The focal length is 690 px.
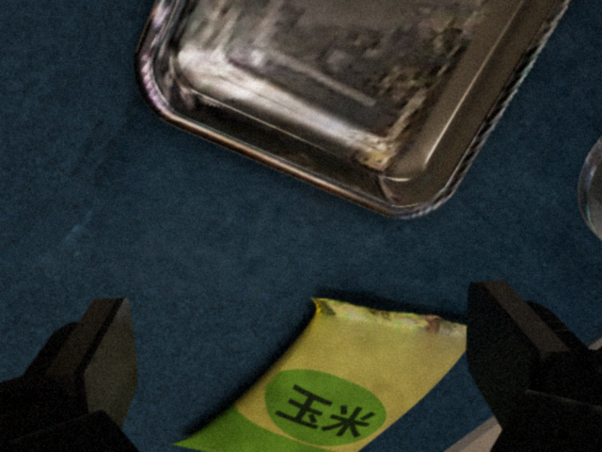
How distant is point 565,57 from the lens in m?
0.394

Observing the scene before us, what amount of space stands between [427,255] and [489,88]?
114 millimetres

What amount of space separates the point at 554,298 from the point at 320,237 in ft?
0.553

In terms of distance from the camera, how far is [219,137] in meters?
0.376

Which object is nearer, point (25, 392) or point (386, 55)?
point (25, 392)

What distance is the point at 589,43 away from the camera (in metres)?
0.391

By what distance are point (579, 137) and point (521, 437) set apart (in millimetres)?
371

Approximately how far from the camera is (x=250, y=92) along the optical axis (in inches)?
15.08

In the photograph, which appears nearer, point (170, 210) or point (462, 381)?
point (170, 210)

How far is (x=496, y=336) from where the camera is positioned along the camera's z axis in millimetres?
135

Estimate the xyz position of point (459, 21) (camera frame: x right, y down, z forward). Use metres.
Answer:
(0.085, -0.110, 0.377)

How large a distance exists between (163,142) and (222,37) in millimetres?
69

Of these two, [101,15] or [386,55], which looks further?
[386,55]

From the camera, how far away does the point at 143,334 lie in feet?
1.483

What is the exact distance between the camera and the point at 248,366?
0.473 meters

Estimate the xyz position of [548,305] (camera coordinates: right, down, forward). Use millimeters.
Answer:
(168, 54, 474)

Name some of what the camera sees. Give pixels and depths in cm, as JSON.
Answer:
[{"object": "yellow green snack bag", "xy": [345, 395], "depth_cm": 45.1}]

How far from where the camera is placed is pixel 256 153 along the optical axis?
0.382 metres
